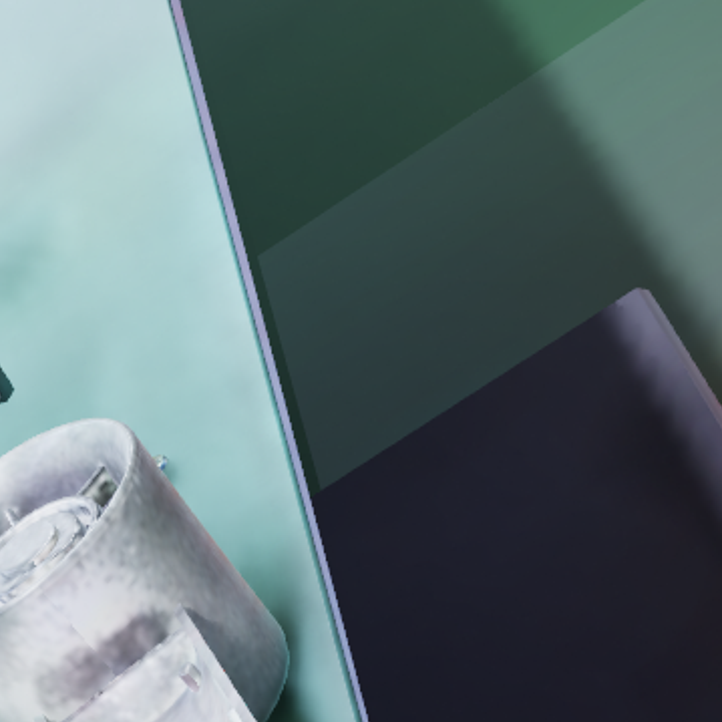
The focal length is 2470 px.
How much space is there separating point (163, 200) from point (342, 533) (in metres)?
0.711

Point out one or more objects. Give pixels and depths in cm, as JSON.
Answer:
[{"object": "grey fan housing", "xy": [115, 562], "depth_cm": 40.7}]

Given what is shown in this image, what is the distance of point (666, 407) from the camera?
1263mm

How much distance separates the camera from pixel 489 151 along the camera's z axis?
2.464 metres

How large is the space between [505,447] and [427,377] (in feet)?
2.792

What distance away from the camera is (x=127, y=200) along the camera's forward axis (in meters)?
0.670

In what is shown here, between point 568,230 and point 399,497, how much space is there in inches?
36.47

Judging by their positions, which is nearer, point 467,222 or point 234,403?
point 234,403

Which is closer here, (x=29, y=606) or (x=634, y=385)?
(x=29, y=606)

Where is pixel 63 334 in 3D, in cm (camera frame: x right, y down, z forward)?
(-7.5, -0.7, 62.2)

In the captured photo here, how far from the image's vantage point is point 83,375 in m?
0.595

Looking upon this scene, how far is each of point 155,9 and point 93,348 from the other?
0.215 metres

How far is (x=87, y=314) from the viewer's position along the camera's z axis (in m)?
0.623

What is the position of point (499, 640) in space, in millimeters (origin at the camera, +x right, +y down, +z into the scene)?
(67, 134, 1187)

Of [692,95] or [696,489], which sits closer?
[696,489]

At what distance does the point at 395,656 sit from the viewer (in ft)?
4.027

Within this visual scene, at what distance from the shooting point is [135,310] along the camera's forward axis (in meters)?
0.607

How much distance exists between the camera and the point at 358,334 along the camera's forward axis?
2.314m
